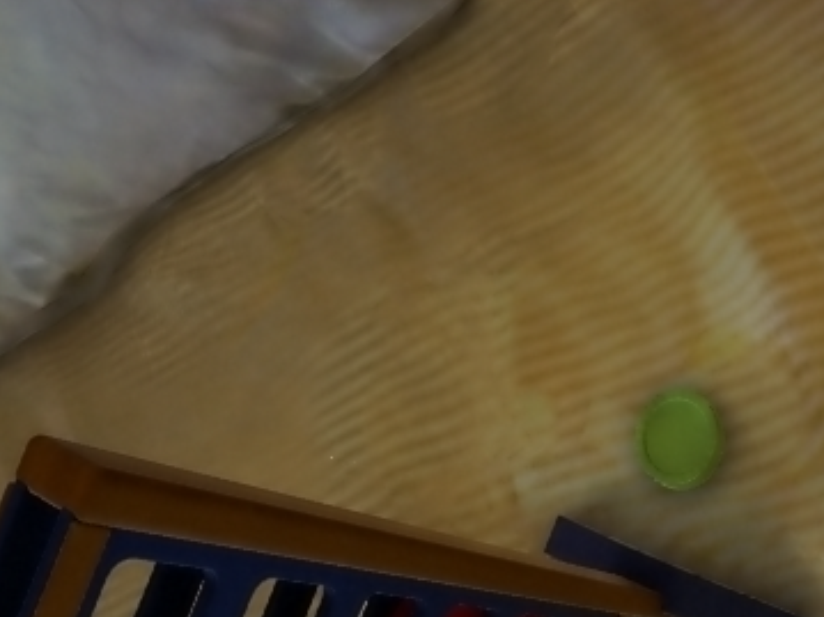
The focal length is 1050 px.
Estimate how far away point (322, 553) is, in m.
0.199
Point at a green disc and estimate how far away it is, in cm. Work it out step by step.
Position in the image: (664, 439)
Endpoints: (679, 388), (679, 490)
Span in pixels = 490 - 388 = 102 px
Actual span: about 3.5 cm
Depth = focal length * actual span / span in pixels = 1050 * 3.5 / 102 = 36.0 cm
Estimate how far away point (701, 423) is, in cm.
35.3
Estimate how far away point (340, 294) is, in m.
0.431
